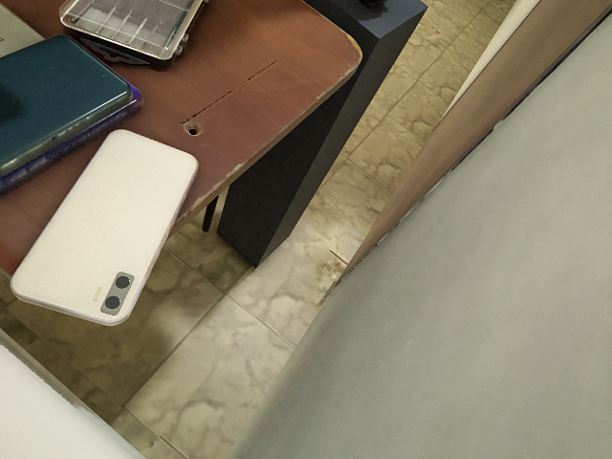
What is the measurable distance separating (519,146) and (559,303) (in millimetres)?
258

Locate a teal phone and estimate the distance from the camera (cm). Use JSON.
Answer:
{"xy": [32, 104], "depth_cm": 25.1}

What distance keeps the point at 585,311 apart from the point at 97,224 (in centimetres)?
25.6

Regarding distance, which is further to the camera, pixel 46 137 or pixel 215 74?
pixel 215 74

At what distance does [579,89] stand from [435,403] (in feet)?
0.983

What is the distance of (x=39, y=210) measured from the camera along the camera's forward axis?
242mm

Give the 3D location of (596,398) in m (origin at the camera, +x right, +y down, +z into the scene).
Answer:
(0.095, 0.055, 0.130)

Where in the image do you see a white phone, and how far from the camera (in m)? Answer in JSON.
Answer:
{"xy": [69, 277], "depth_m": 0.222}

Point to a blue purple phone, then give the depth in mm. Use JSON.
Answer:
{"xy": [93, 132], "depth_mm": 271}

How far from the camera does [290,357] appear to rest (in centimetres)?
93.0

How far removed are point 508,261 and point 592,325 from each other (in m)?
0.101

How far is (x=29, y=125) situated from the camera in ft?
0.798

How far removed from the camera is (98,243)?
0.236 metres

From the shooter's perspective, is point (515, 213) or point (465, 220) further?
point (465, 220)

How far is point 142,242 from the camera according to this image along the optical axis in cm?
24.5

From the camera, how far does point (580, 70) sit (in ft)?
1.225

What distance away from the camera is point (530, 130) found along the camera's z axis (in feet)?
1.288

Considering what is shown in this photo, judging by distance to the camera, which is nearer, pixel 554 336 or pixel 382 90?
pixel 554 336

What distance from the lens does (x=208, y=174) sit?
29.4 cm

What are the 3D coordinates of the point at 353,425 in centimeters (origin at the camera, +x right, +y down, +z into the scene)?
(3.6, 15.0, 30.3)
